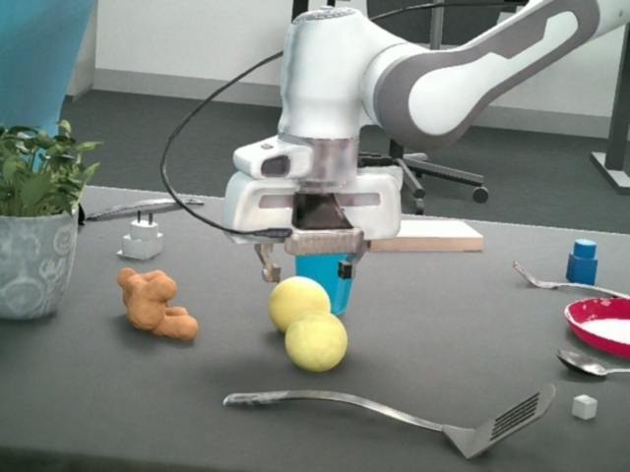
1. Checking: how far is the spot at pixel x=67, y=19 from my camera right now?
About 2.27 meters.
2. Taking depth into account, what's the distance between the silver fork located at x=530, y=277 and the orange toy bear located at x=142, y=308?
That's roughly 0.59 meters.
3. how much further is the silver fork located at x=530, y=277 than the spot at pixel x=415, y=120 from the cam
The silver fork located at x=530, y=277 is 0.46 meters farther back.
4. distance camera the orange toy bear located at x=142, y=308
Close to 1.43 meters.
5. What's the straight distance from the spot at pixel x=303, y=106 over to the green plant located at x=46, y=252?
It's about 0.32 meters.
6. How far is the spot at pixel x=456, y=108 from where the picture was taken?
Roughly 1.33 meters from the viewpoint.
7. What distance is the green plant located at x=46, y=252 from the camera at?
Approximately 1.44 meters.
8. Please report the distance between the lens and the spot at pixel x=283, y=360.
Its depth is about 1.42 meters.
